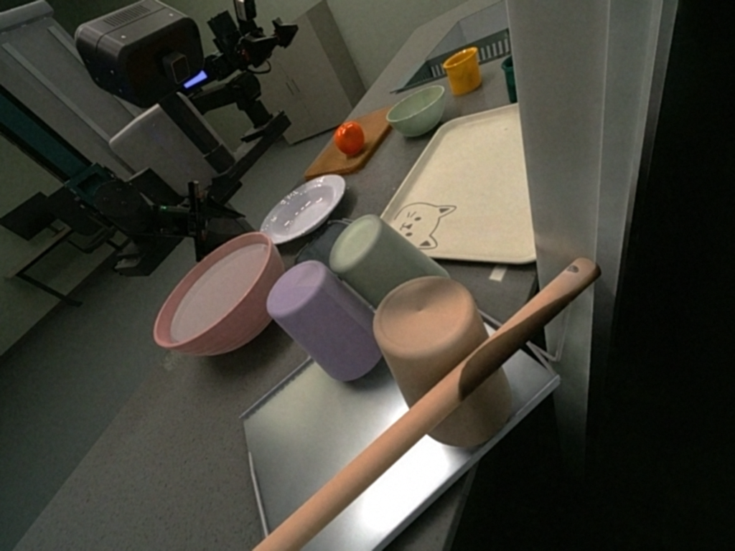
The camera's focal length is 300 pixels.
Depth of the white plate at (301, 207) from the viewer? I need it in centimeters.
Approx. 72.7 centimetres
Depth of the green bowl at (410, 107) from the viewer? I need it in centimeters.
Approx. 73.6 centimetres
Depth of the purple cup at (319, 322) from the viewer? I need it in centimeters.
Approx. 25.8 centimetres
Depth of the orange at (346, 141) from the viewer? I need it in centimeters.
Approx. 72.1 centimetres
